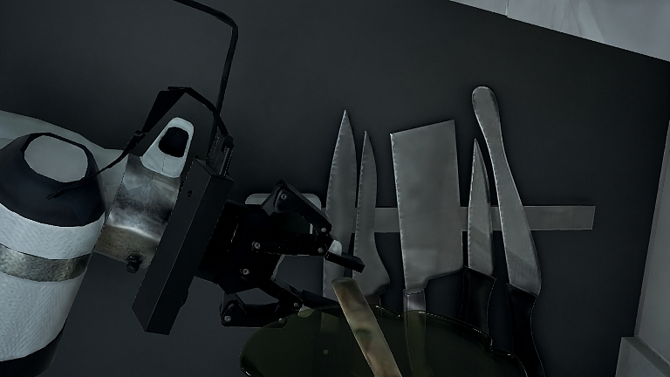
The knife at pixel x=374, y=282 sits 94 cm from the camera.
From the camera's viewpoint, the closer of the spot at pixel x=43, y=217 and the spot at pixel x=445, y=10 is the spot at pixel x=43, y=217.
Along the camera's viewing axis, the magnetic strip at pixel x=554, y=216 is 96 cm out.
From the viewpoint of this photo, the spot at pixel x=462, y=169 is 93 cm away.
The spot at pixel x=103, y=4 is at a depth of 81 cm.
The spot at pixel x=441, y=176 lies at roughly 92 cm from the camera.
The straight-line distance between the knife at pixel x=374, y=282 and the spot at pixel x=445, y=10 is 30 cm.
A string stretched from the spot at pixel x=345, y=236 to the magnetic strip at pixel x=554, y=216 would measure 24 cm.
